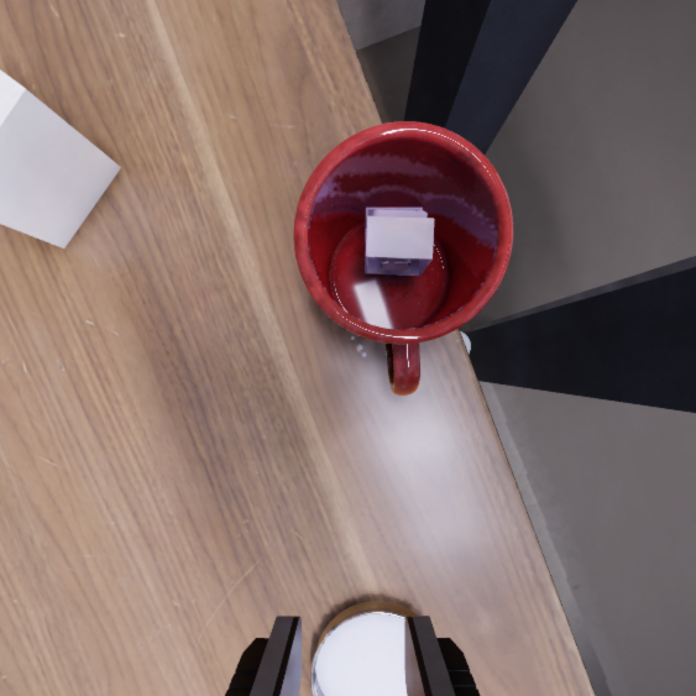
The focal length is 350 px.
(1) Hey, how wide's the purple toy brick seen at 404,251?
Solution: Roughly 3.1 centimeters
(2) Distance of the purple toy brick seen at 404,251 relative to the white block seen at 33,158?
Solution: Roughly 20.0 centimeters
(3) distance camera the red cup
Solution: Roughly 22.0 centimeters
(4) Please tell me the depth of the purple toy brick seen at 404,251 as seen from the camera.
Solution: Roughly 16.4 centimeters
